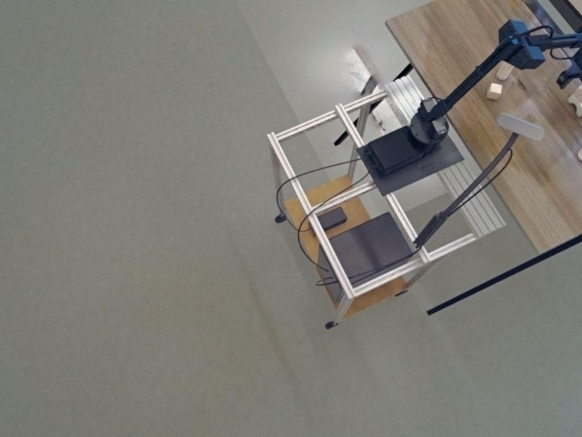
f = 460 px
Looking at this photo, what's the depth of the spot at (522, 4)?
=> 1.39 meters
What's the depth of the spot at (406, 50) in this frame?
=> 1.35 meters
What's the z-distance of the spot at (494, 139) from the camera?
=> 1.25 meters
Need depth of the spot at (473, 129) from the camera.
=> 1.27 meters
